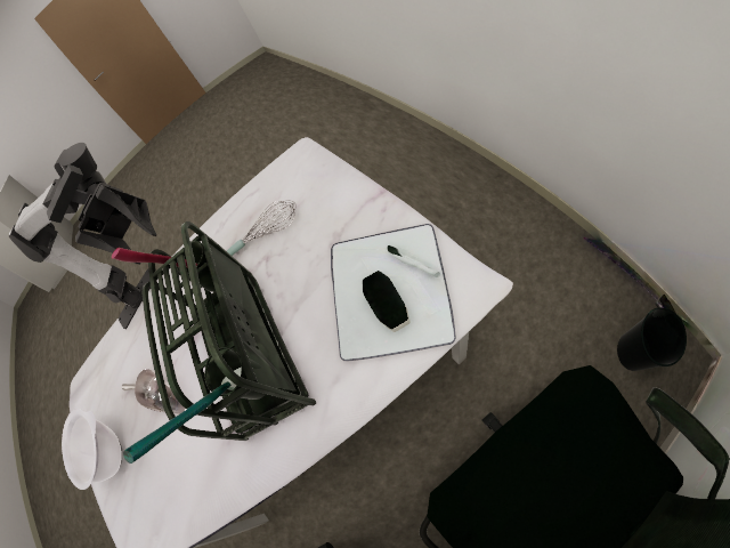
When you look at this picture and think about how far things are from the camera, which would you say is nearer, the utensil seen at x=147, y=257 or the whisk seen at x=238, y=244?
The utensil.
When you look at this picture and think about how far things are from the camera, which would you say is nearer, the whiteboard eraser seen at x=383, y=309 or the spot at pixel x=467, y=63?
The whiteboard eraser seen at x=383, y=309.
When you look at this picture and think about how far things are from the camera, which would you say is nearer, the spot at pixel x=346, y=136 or the spot at pixel x=83, y=258?
The spot at pixel x=83, y=258.
When you look at this picture and think about how far things are from the camera, which would you say is nearer, the spot at pixel x=473, y=395 or the white mixing bowl seen at x=84, y=465?
The white mixing bowl seen at x=84, y=465.
When you look at this picture and think about how far things are from the camera, which would you say is nearer, the spot at pixel x=591, y=295 or the whiteboard marker seen at x=394, y=254?
The whiteboard marker seen at x=394, y=254.
